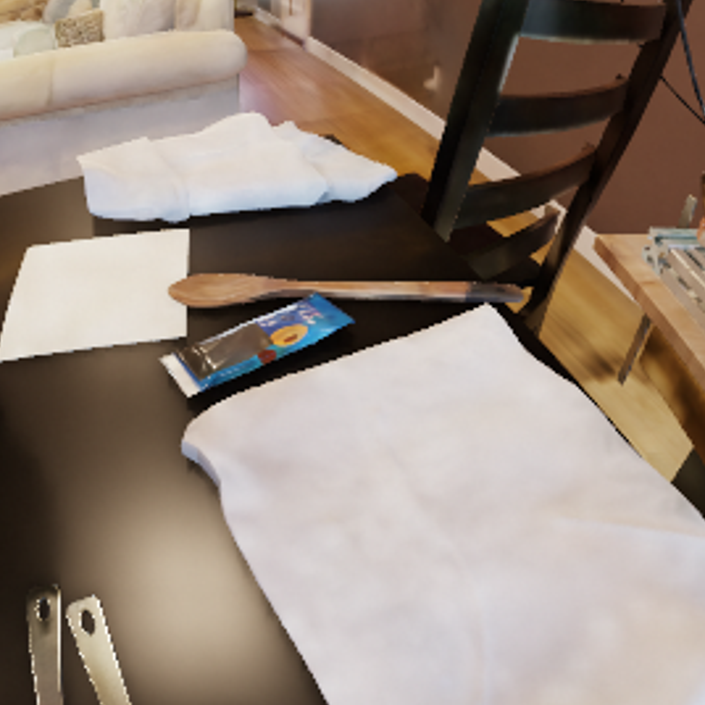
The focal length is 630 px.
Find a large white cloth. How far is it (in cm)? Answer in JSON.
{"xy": [482, 532], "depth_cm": 33.5}
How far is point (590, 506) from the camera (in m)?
0.349
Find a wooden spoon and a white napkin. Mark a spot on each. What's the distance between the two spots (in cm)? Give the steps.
Wooden spoon: at (224, 293), depth ≈ 51.4 cm
White napkin: at (46, 311), depth ≈ 49.9 cm
Offset across the image ≈ 15.4 cm
Depth offset = 51.4 − 49.9 = 1.5 cm
Total distance = √(offset across the image² + depth offset²) = √(15.4² + 1.5²) = 15.5 cm
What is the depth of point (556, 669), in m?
0.286
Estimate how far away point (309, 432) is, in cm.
38.9
